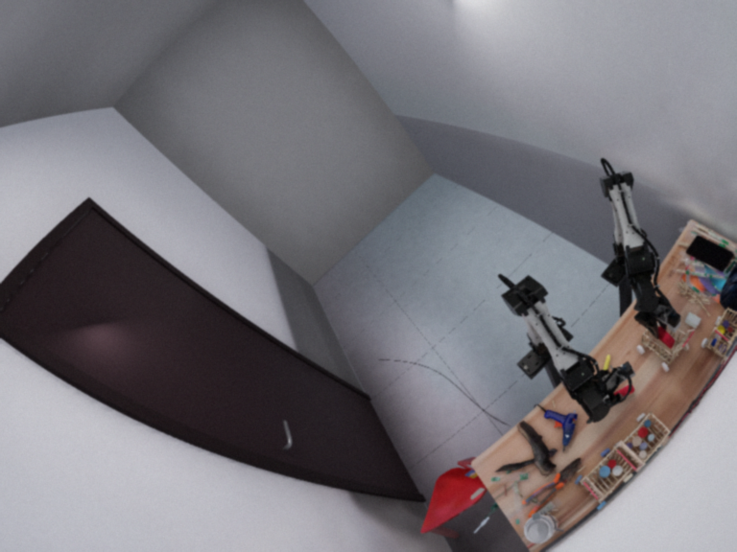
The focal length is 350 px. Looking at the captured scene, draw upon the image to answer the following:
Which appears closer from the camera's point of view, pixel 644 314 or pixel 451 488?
pixel 644 314

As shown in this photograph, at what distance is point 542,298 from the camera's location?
74.3cm

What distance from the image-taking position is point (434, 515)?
3.922 feet

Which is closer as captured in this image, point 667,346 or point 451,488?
point 667,346

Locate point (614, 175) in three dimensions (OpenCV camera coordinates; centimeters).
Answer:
(66.2, -27.0, 74.4)

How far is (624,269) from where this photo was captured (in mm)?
1019

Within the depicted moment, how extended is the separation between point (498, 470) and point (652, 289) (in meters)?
0.698

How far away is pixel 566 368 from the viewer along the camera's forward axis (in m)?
0.712

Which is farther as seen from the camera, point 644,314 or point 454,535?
point 454,535

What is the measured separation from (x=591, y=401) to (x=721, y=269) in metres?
0.747

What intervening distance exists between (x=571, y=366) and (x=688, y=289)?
2.060 ft

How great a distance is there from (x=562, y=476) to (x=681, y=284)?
0.754 metres

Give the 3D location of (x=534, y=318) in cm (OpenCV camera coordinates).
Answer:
(39.0, 10.0, 74.6)

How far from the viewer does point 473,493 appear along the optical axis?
1.168 meters

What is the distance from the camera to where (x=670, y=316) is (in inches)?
25.83

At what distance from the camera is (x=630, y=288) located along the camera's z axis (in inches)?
44.60

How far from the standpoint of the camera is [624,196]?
731 millimetres
